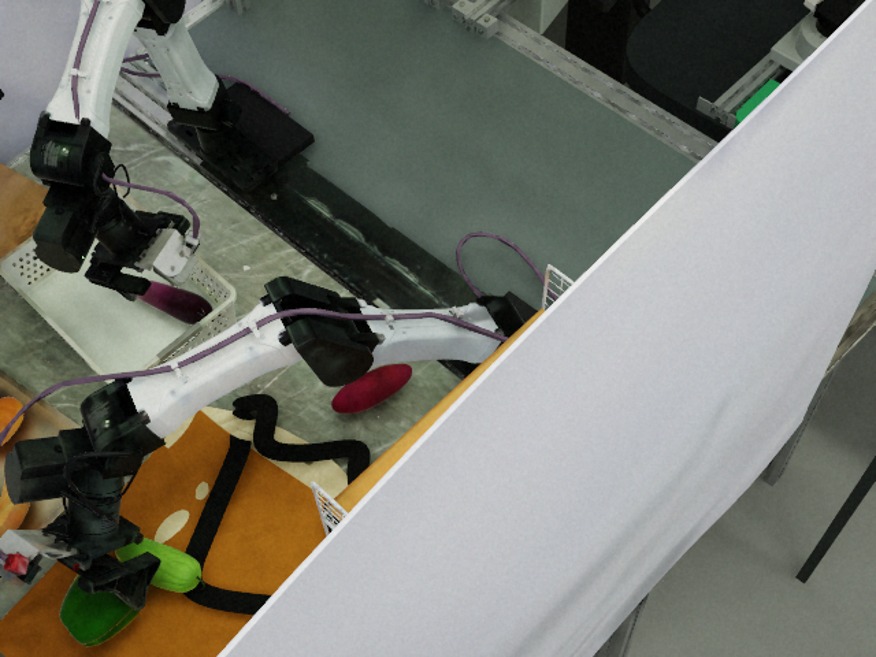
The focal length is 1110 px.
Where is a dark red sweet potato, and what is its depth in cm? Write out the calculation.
Position in the image: (360, 396)
Edge pixels: (335, 410), (410, 365)
Span in the image = sqrt((410 - 335)**2 + (410 - 365)**2) = 87 px
Real span ~ 11.9 cm
Depth = focal length * real span / span in the image = 1110 * 11.9 / 87 = 151.8 cm
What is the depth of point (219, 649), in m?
1.338
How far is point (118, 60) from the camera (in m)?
1.336
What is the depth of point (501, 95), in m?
1.819
